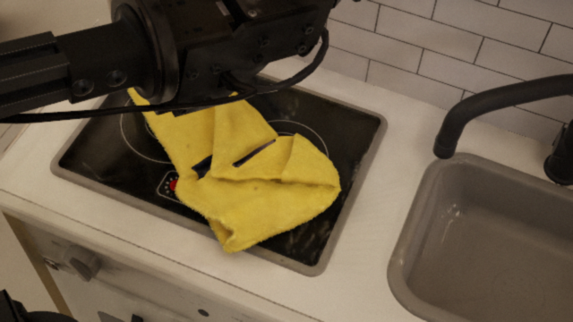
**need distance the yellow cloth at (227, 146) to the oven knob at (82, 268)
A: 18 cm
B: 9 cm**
A

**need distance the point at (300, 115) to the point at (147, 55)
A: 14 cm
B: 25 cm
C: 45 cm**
C

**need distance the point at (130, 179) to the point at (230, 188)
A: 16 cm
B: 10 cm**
B

